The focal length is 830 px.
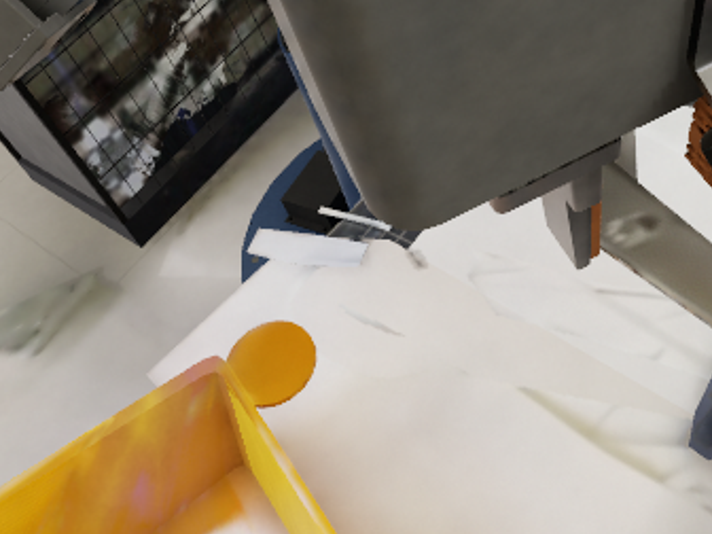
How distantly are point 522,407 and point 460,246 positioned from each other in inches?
3.96

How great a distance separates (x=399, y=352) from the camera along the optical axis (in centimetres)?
41.8

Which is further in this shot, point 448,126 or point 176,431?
point 176,431

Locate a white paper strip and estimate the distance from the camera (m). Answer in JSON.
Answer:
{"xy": [327, 251], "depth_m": 0.470}

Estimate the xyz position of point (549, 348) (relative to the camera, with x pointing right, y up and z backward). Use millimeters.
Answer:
(89, -37, -396)

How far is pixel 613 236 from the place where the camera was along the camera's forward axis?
0.221 m

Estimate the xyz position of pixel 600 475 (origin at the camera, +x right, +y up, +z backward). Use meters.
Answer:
(0.100, -0.085, -0.355)

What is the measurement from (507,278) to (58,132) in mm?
1246

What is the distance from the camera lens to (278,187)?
1316mm

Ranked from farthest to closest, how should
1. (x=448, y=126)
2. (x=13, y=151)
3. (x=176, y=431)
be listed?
(x=13, y=151), (x=176, y=431), (x=448, y=126)

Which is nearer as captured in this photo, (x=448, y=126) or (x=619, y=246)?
(x=448, y=126)

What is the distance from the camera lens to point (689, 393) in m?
0.365

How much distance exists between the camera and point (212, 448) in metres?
0.383

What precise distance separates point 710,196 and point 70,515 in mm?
341

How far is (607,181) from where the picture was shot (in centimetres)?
23.2

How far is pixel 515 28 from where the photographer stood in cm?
11.3

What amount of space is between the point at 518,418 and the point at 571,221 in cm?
19.7

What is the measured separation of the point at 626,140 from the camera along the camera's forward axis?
242 mm
